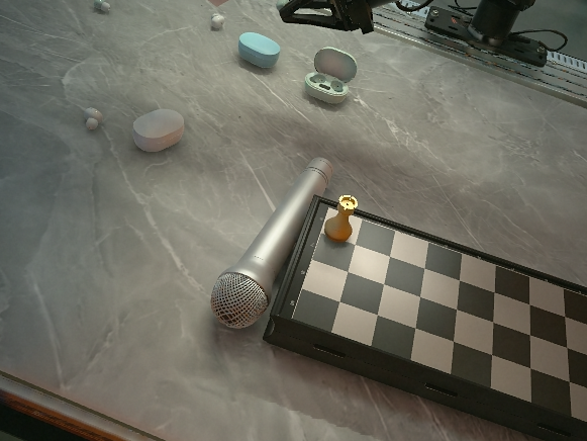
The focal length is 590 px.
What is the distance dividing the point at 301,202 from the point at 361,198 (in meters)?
0.101

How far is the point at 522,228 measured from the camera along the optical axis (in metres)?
0.699

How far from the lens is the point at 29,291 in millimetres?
518

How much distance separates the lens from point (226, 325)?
20.23 inches

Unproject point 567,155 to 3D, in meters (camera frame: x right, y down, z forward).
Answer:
(0.383, -0.091, 0.825)

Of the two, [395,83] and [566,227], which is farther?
[395,83]

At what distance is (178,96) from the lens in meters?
0.734

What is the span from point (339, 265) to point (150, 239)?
0.187 m

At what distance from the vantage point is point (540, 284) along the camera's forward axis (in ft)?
1.905

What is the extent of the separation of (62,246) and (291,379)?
0.246 metres

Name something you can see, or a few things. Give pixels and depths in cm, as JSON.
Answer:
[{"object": "light green charging case", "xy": [331, 68], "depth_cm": 80.4}, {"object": "white charging case", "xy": [161, 122], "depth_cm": 65.3}, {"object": "silver microphone", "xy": [286, 231], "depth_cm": 56.9}, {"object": "light blue charging case", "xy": [267, 51], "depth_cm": 79.4}]

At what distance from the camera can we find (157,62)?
2.538ft

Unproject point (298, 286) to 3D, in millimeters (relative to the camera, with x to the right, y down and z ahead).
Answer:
(4, 58, 521)

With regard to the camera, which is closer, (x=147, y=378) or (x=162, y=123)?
(x=147, y=378)

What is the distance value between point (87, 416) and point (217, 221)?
0.739 ft

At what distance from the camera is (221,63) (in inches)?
31.54

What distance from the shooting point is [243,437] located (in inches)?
18.51

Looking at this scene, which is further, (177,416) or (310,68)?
(310,68)
